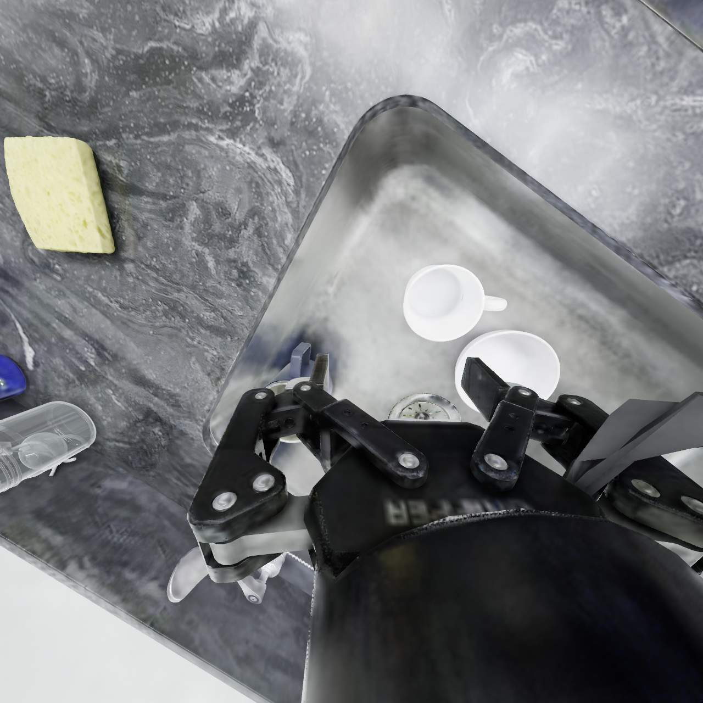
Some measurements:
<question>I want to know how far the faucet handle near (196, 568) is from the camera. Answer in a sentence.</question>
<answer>That's 23.2 cm.</answer>
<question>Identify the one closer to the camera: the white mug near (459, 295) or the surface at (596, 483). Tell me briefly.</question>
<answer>Should be the surface at (596, 483).</answer>
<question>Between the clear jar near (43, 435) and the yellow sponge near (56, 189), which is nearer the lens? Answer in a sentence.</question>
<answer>The yellow sponge is closest.</answer>
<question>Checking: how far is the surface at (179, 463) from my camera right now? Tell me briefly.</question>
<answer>Estimated at 31.9 cm.</answer>
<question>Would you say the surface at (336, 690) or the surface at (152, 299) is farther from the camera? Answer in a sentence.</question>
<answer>It would be the surface at (152, 299).</answer>
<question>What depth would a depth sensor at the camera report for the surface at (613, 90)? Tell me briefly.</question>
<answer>Around 14.8 cm.</answer>
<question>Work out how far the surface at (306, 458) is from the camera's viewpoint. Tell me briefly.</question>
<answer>38.2 cm or so.</answer>
